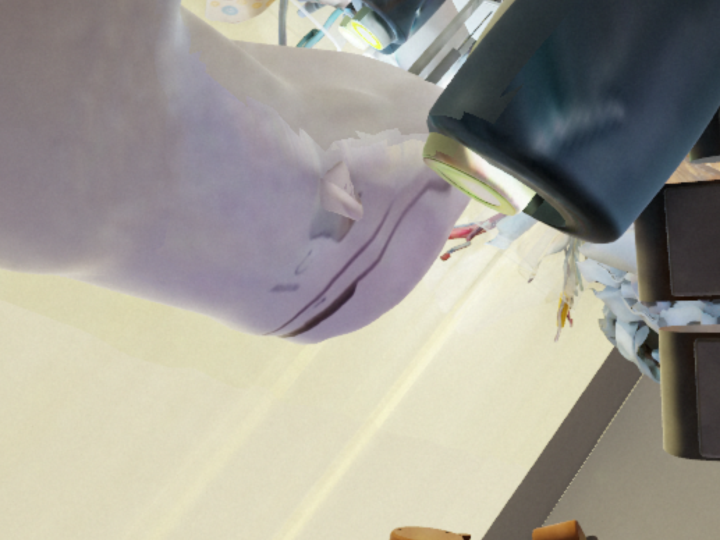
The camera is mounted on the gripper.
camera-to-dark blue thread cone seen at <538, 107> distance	3.9 inches
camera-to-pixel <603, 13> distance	3.8 inches
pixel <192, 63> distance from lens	5.8 inches
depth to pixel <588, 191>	3.9 inches
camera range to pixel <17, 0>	4.2 inches
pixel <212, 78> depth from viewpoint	6.0 inches
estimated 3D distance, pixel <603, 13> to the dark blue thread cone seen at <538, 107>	0.9 inches
